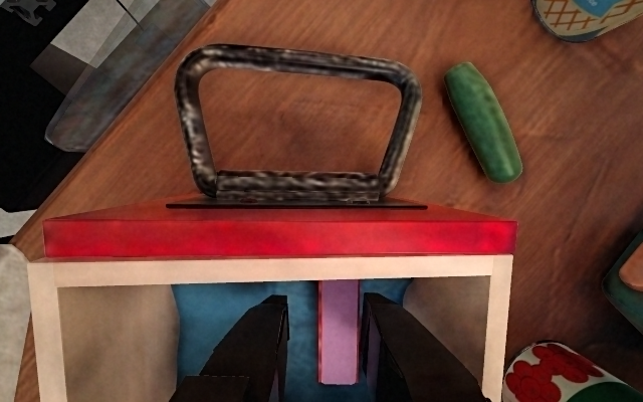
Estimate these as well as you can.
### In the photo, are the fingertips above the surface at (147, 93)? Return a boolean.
False.

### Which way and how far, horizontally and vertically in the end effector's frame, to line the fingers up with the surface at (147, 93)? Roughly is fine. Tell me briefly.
It's 0.09 m to the left and 0.09 m up.

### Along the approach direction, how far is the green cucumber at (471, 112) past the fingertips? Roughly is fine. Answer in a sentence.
Along the tool axis, the green cucumber at (471, 112) sits beyond the tool tip by 0.05 m.

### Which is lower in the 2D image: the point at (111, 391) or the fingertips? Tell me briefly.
The point at (111, 391) is lower in the 2D image.

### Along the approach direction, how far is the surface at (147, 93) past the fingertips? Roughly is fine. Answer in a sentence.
Along the tool axis, the surface at (147, 93) sits beyond the tool tip by 0.05 m.

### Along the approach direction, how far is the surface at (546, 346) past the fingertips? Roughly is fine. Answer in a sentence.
Along the tool axis, the surface at (546, 346) sits beyond the tool tip by 0.07 m.

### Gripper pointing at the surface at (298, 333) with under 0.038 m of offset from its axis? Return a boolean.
true

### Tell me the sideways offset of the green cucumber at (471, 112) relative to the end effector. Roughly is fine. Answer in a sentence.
The side offset from the fingertips to the green cucumber at (471, 112) works out to 0.08 m to the right.

